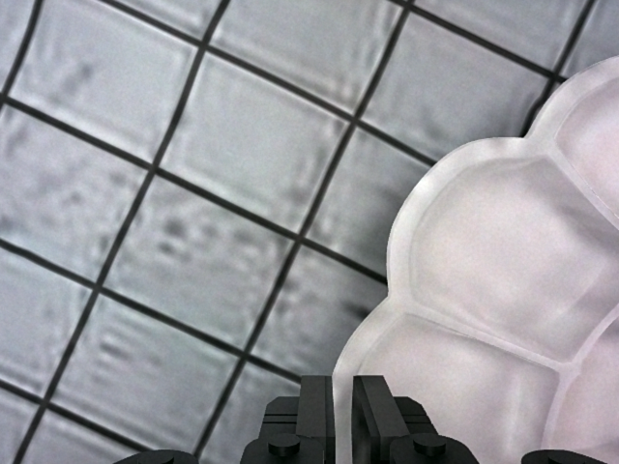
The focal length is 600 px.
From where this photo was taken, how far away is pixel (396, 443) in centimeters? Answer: 9.3 cm
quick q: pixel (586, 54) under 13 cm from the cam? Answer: No
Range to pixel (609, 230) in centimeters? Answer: 13.2 cm
